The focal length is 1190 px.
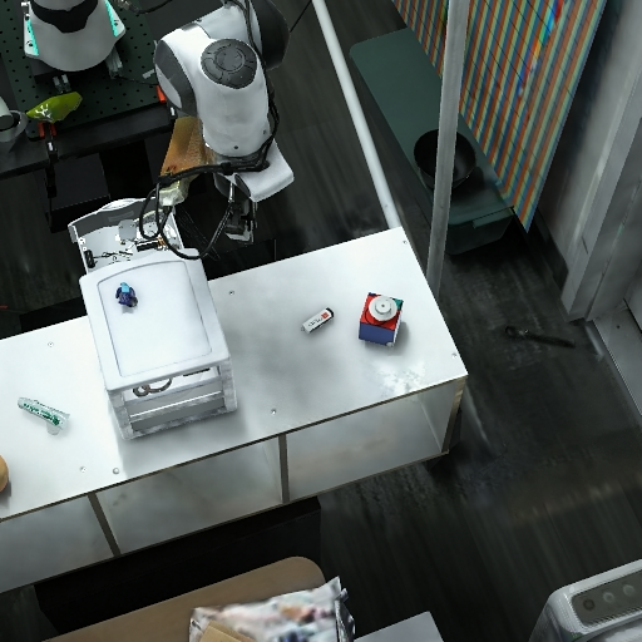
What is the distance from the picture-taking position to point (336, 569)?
2.575 meters

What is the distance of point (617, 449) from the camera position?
106.92 inches

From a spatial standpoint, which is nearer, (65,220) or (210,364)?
(210,364)

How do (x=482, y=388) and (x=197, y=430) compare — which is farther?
(x=482, y=388)

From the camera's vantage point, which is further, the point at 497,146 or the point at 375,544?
the point at 497,146

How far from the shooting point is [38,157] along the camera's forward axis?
2136 mm

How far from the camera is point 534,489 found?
2.667 metres

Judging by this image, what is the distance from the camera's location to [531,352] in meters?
2.836

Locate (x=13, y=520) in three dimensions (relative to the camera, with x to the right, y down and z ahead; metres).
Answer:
(-0.531, 0.345, 2.055)

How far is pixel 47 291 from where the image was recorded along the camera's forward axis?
2911 millimetres

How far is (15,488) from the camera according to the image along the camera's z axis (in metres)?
1.766

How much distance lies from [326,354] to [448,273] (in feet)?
3.665

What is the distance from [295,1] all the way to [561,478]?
1566 millimetres

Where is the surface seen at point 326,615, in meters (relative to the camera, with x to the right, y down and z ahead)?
(0.008, 0.432, 1.748)

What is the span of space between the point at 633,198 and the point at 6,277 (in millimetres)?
1504

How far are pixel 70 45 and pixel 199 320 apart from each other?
27.32 inches

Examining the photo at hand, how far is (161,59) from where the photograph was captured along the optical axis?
4.945 ft
